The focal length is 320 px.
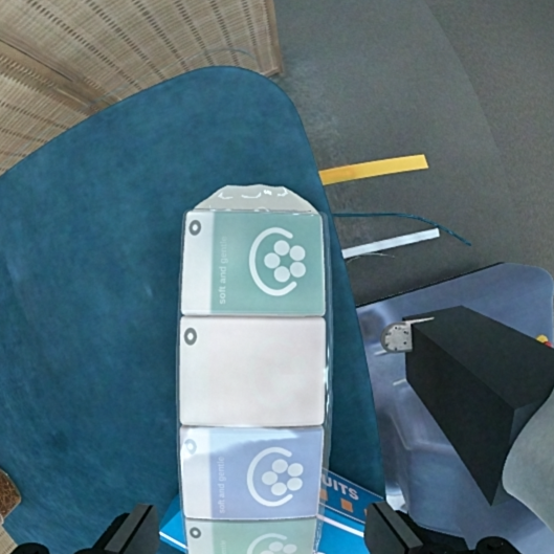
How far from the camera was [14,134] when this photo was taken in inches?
19.89

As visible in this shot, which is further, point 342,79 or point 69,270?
point 342,79

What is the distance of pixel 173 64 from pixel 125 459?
0.813 meters

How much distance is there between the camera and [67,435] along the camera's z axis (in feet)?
0.841

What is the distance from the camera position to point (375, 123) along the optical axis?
89.9 centimetres

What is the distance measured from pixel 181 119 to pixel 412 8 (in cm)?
123.9

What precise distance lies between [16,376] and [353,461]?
0.360 m

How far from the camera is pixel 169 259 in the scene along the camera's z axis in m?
0.228

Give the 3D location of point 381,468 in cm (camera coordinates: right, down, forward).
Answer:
(9.8, 17.0, 23.9)

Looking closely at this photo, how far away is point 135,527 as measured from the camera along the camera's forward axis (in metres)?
0.075

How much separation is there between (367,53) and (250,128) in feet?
3.221

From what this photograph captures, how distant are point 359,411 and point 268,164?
199 millimetres

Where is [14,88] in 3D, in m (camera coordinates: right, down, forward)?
(-0.504, -0.389, 0.394)

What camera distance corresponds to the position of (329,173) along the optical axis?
36.47 inches

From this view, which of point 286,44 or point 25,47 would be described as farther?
point 286,44

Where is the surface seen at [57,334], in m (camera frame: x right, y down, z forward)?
(-0.205, 0.051, 0.243)

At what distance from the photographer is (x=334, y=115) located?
2.968ft

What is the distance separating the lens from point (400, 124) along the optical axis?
89.3 cm

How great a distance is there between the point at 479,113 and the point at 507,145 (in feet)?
0.493

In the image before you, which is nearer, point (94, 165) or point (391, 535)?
point (391, 535)

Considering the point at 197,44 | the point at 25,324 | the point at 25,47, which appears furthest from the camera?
the point at 197,44

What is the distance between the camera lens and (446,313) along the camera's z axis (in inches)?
22.15

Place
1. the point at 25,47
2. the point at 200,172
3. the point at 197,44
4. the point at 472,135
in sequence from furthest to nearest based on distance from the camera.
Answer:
the point at 472,135
the point at 197,44
the point at 25,47
the point at 200,172
